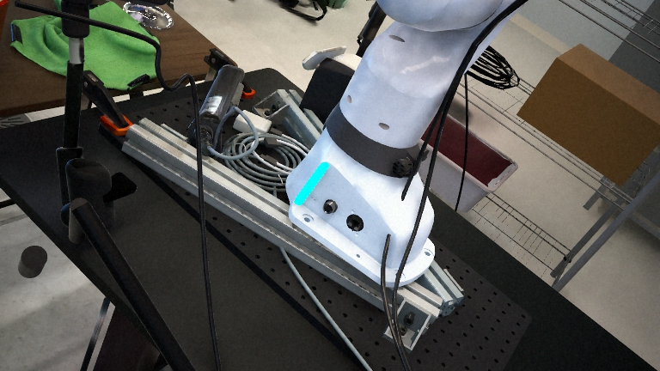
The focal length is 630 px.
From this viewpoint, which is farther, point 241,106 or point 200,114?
point 241,106

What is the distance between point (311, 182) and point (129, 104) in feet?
1.10

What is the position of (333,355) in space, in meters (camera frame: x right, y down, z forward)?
(0.004, 0.197, 0.733)

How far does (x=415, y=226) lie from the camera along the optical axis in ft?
2.52

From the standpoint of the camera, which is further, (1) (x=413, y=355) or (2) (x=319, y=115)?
(2) (x=319, y=115)

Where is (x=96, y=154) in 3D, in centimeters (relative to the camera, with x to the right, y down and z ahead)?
(-30.3, -4.1, 82.1)

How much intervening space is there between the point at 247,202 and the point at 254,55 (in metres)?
2.19

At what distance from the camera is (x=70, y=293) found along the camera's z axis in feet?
5.03

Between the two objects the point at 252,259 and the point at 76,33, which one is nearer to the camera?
the point at 76,33

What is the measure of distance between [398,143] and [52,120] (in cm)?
45.7

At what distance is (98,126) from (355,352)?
18.20 inches

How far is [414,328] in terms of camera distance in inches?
31.16

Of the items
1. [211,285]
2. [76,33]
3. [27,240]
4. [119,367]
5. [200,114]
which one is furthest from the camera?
[27,240]

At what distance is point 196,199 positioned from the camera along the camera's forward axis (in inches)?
32.16

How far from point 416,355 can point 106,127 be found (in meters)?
0.50

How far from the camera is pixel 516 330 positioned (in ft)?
2.93

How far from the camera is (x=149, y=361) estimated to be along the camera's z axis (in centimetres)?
135.9

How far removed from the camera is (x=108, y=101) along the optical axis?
85.2 cm

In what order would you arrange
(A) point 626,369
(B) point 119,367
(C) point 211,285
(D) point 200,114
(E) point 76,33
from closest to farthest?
(E) point 76,33 < (C) point 211,285 < (D) point 200,114 < (A) point 626,369 < (B) point 119,367

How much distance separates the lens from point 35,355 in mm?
1378

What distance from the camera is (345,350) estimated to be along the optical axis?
2.418 feet

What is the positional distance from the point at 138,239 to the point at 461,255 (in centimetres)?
50.8

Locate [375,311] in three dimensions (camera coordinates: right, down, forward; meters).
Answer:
(0.058, 0.160, 0.801)
